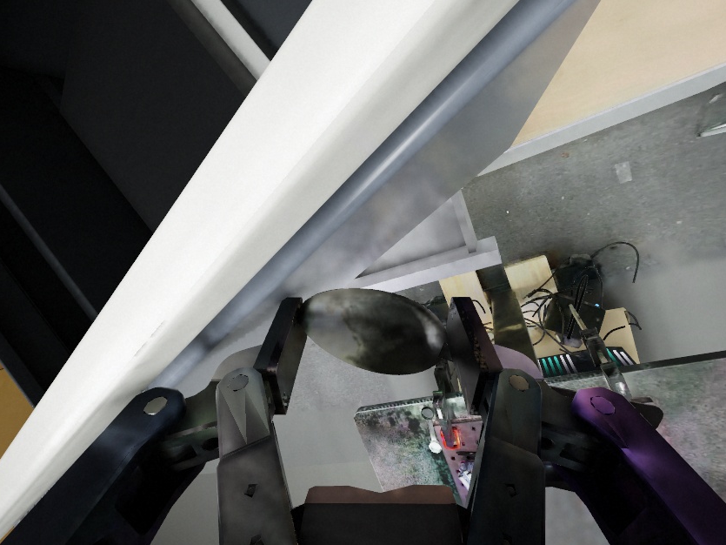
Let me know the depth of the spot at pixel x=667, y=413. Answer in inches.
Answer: 15.9
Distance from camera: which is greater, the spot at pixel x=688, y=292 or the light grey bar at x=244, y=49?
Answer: spot at pixel x=688, y=292
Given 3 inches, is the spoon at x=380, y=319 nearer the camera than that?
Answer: No
